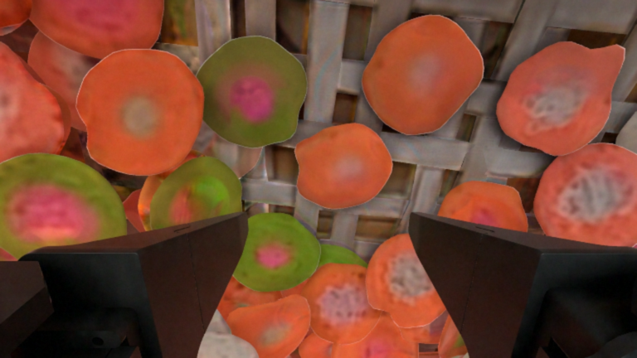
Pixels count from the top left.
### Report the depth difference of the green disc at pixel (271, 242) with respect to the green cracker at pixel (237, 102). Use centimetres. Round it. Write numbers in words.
four centimetres

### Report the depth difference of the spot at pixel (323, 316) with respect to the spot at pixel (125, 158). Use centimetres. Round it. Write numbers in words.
eight centimetres

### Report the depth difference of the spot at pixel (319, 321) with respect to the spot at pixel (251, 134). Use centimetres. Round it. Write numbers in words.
five centimetres

